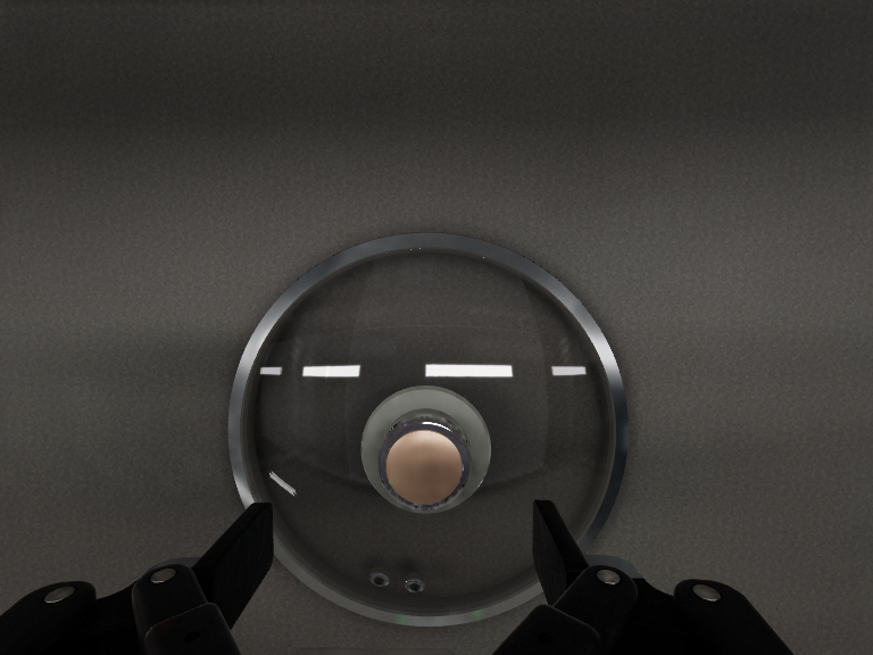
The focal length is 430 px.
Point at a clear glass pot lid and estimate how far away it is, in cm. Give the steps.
Position in the image: (502, 371)
Opposite edges: (228, 429), (628, 429)
Size in pixels = 628 − 228 = 400 px
Real size ≈ 24.2 cm
Depth = focal length × real size ÷ size in pixels = 430 × 24.2 ÷ 400 = 26.0 cm
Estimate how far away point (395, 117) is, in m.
0.261
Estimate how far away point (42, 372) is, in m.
0.273
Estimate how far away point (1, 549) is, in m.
0.281
